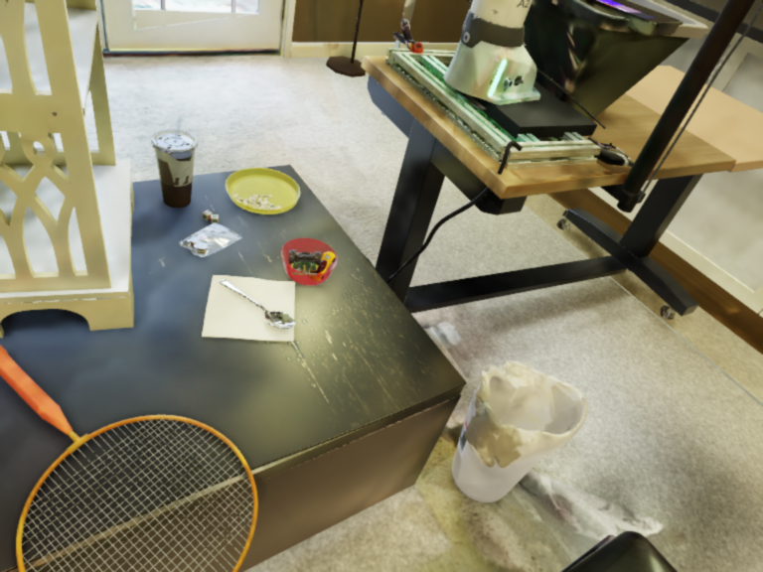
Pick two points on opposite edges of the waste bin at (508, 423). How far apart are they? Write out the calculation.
Actual size ≈ 20.0 cm
Edges: (465, 420), (558, 448)
Apparent size = √((558 − 465)² + (448 − 420)²) = 97 px
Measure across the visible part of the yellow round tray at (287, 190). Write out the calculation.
Actual size ≈ 17.9 cm
Edges: (226, 191), (299, 191)
Apparent size = 299 − 226 = 73 px
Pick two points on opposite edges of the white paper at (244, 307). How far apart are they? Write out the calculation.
Actual size ≈ 16.6 cm
Edges: (206, 305), (293, 311)
Apparent size = √((293 − 206)² + (311 − 305)²) = 87 px
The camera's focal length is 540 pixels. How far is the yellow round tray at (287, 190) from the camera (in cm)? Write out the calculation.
Distance = focal length × actual size / apparent size = 540 × 17.9 / 73 = 132.4 cm
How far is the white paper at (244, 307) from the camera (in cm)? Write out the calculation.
Distance = focal length × actual size / apparent size = 540 × 16.6 / 87 = 103.0 cm
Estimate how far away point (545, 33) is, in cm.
119.1
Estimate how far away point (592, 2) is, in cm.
106.7
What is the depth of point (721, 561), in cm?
133.8
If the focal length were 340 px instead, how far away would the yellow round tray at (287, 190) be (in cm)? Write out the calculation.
Distance = focal length × actual size / apparent size = 340 × 17.9 / 73 = 83.4 cm
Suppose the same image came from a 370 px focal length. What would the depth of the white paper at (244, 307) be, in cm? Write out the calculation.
Distance = focal length × actual size / apparent size = 370 × 16.6 / 87 = 70.6 cm
